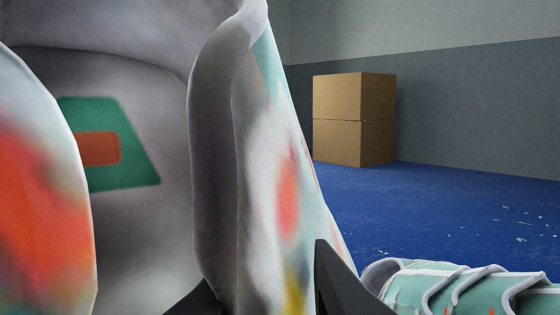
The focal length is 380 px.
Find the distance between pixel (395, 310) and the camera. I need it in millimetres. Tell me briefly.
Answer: 600 mm, roughly.
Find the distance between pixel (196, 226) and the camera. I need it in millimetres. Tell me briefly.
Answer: 70 mm, roughly.
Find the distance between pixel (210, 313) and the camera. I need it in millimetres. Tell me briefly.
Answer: 71 mm, roughly.
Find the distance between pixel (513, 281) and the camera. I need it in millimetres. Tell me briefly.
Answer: 482 mm, roughly.
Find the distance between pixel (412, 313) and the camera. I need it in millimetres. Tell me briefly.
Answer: 565 mm, roughly.
